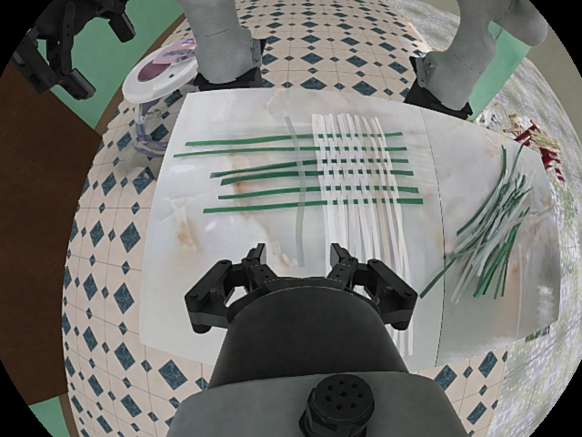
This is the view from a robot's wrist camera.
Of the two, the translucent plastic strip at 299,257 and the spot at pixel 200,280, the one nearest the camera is the spot at pixel 200,280.
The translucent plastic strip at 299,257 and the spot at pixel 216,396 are 12 in apart.
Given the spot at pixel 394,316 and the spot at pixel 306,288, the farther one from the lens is the spot at pixel 394,316.
